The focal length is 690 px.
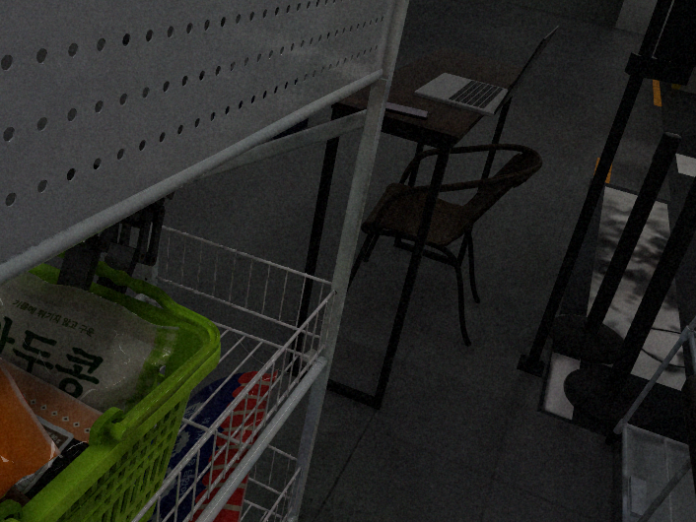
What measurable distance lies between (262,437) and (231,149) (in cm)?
37.0

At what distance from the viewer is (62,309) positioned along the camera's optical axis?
0.499 meters

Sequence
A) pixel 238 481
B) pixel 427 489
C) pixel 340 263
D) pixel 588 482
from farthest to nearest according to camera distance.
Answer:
pixel 588 482, pixel 427 489, pixel 340 263, pixel 238 481

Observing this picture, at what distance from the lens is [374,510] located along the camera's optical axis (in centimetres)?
180.6

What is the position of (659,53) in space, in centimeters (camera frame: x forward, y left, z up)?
(199.0, -89.6, 59.7)

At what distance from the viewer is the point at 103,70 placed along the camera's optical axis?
10.99 inches

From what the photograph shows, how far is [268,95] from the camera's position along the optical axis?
17.34 inches

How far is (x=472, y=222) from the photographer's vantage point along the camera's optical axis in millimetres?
2383

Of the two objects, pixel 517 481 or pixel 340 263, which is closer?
pixel 340 263

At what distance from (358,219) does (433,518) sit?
1319 millimetres

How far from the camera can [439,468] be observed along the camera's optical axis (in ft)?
6.511

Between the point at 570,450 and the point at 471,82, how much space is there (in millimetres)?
1225

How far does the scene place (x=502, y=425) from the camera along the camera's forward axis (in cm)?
220.0

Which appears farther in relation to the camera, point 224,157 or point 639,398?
point 639,398

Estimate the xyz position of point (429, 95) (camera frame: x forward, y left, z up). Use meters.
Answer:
(2.030, -0.238, 0.487)

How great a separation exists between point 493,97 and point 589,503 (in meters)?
1.235

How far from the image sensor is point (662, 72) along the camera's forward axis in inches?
78.95

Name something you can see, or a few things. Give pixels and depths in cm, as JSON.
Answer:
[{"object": "snack rack", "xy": [147, 170], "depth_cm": 33.5}, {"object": "high table", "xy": [414, 75], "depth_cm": 229.1}, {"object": "post", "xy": [683, 233], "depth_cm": 208.3}, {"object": "laptop", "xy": [477, 98], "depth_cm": 208.8}, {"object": "chair", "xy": [504, 178], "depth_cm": 224.5}]
